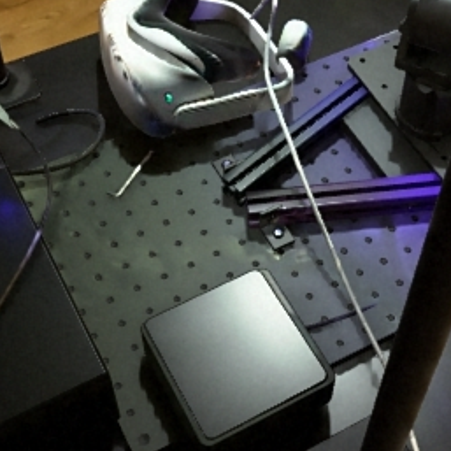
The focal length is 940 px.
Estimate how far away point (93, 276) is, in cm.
81.9
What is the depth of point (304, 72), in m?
0.972
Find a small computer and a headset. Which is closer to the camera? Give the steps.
Small computer: pixel (223, 346), depth ≈ 74.0 cm
Headset: pixel (158, 65), depth ≈ 86.1 cm
Comparison: 74.0 < 86.1
Closer: small computer
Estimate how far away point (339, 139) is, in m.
0.920
